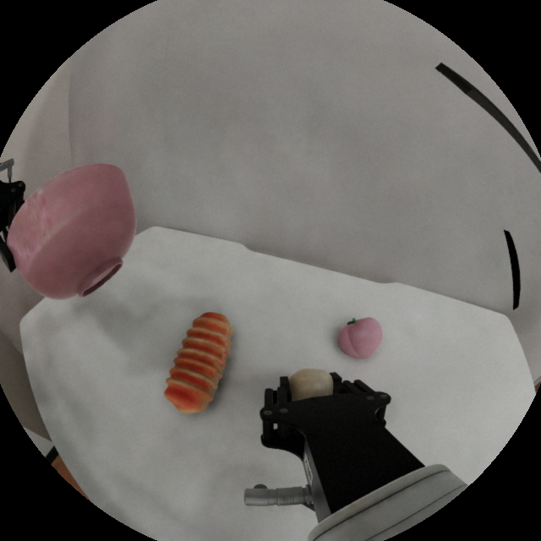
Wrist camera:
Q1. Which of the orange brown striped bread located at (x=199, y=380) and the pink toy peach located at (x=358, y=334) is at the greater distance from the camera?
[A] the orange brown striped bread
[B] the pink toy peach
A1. B

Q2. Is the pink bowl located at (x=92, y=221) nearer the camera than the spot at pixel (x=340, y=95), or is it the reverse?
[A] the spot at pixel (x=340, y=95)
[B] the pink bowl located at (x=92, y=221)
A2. B

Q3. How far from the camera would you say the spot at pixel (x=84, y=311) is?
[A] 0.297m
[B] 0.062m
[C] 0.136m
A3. A

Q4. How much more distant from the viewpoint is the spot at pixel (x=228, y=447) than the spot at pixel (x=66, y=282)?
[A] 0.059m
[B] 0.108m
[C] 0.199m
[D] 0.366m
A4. A

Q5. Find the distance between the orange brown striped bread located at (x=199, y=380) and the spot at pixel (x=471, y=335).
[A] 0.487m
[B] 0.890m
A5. A

